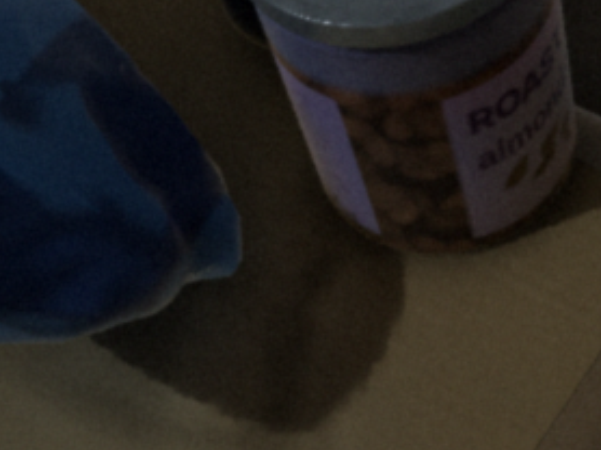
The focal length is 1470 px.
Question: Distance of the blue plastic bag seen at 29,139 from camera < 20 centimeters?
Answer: No

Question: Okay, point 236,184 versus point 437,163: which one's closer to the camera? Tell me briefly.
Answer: Point 437,163, I think.

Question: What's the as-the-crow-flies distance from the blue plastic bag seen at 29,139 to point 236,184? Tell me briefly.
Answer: Approximately 12.8 centimeters.

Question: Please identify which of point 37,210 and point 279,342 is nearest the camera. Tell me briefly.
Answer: point 37,210

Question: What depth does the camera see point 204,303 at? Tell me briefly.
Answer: 46.2 centimeters.

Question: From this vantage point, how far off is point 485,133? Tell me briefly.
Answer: Somewhere near 40.2 centimeters.

